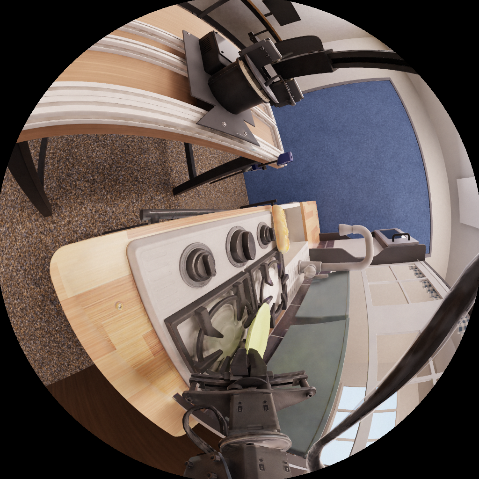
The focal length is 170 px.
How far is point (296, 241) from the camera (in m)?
0.679
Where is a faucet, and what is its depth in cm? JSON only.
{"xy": [343, 228], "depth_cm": 43.4}
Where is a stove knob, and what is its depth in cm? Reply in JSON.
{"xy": [203, 261], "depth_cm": 16.1}
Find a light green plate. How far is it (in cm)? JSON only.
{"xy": [260, 324], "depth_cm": 19.9}
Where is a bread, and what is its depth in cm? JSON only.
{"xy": [278, 211], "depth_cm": 32.9}
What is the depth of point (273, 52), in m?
0.110
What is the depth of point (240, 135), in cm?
22.0
